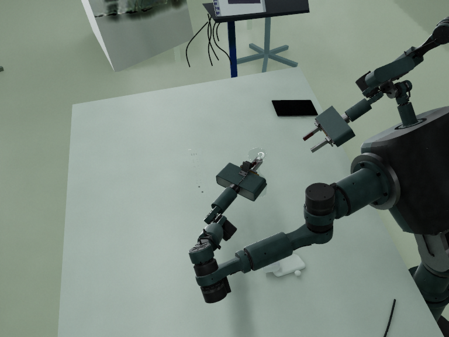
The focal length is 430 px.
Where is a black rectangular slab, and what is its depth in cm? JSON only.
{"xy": [292, 107], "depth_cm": 210.5}
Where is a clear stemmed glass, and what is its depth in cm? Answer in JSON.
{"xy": [261, 154], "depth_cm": 148.7}
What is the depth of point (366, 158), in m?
1.185
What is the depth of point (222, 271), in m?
1.075
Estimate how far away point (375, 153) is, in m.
1.193
